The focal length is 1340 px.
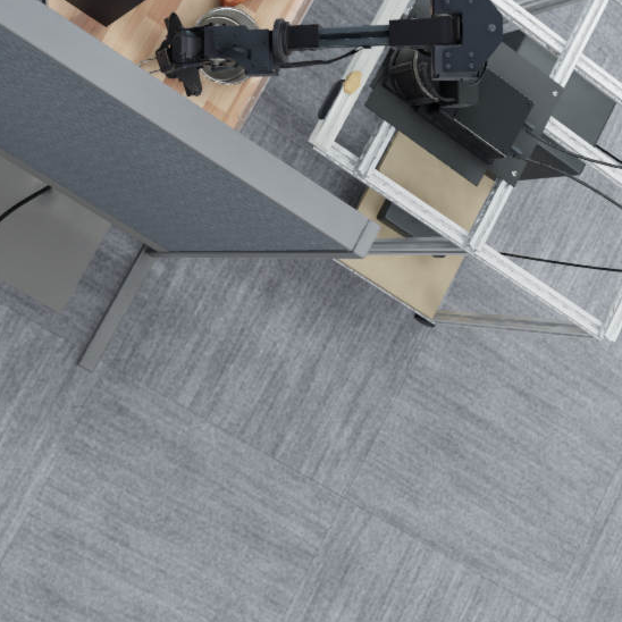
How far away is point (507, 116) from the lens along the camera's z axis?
5.838 feet

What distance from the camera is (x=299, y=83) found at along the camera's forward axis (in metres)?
2.367

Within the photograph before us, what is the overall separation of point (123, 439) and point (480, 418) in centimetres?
69.3

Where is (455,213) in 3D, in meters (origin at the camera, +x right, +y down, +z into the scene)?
(0.258, -0.173, 2.402)

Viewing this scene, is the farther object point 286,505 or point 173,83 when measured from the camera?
point 286,505

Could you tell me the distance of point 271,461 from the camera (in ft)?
7.792

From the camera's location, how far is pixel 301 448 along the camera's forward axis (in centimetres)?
239.7

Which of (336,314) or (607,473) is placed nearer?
(336,314)

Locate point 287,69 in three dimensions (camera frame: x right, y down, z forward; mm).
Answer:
(-41, -425, 2358)

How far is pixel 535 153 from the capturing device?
7.217ft

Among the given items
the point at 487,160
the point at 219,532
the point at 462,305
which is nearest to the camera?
the point at 487,160

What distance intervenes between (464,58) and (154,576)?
48.07 inches

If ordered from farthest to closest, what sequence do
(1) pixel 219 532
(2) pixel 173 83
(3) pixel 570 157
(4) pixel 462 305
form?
1. (4) pixel 462 305
2. (1) pixel 219 532
3. (3) pixel 570 157
4. (2) pixel 173 83

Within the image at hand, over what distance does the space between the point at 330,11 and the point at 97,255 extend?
61.1cm

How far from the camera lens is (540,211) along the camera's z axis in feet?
8.453

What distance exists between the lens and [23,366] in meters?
2.193

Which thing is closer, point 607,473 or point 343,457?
point 343,457

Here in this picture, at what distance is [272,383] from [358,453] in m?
0.213

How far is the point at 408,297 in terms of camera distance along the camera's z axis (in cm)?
237.1

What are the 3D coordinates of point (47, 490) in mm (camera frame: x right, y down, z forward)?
(-436, 297, 2217)

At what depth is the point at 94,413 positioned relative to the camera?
224.4 centimetres

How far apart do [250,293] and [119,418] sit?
0.314m

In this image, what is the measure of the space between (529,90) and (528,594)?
1129 millimetres
